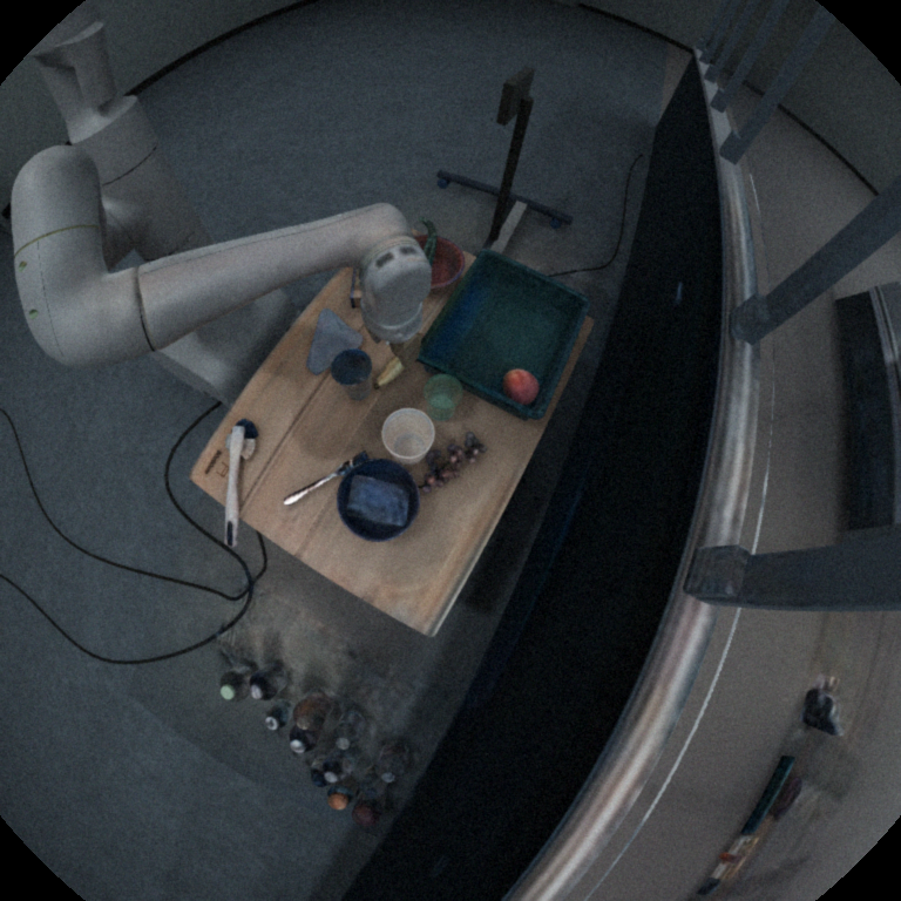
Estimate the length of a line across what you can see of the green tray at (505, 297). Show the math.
True span ≈ 26.9 cm
Edges: (445, 303), (566, 363)
Span in the image = √((566 - 445)² + (363 - 303)²) = 135 px
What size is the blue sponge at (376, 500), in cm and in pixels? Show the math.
True span ≈ 10.2 cm
Edges: (349, 495), (408, 506)
Span in the image = √((408 - 349)² + (506 - 495)²) = 60 px
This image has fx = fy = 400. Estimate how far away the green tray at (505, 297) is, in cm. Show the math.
Depth = focal length × true span / span in the image = 400 × 26.9 / 135 = 79.7 cm
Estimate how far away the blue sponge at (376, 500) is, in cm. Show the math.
Depth = focal length × true span / span in the image = 400 × 10.2 / 60 = 68.0 cm
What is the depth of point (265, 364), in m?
0.79
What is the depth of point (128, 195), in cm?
42.8
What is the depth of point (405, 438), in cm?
76.4
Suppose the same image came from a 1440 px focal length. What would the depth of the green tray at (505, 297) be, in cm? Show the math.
Depth = focal length × true span / span in the image = 1440 × 26.9 / 135 = 286.9 cm
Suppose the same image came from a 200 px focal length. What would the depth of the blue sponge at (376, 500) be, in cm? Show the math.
Depth = focal length × true span / span in the image = 200 × 10.2 / 60 = 34.0 cm
